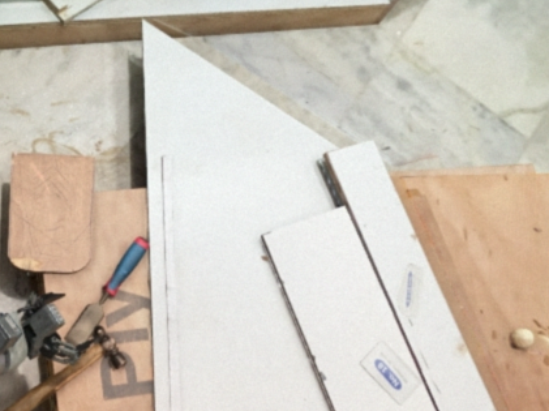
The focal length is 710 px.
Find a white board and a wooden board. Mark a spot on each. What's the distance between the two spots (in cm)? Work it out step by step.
White board: at (343, 296), depth ≈ 149.3 cm
Wooden board: at (42, 242), depth ≈ 142.0 cm
Difference across the image ≈ 62.9 cm
Depth difference = 149.3 - 142.0 = 7.3 cm
Straight-line distance = √(difference across the image² + depth difference²) = √(62.9² + 7.3²) = 63.3 cm
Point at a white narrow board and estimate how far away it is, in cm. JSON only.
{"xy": [389, 230], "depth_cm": 155.0}
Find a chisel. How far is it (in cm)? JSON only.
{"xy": [81, 329], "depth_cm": 139.1}
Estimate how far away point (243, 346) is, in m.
1.444
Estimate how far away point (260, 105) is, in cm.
162.4
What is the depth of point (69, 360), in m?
1.241
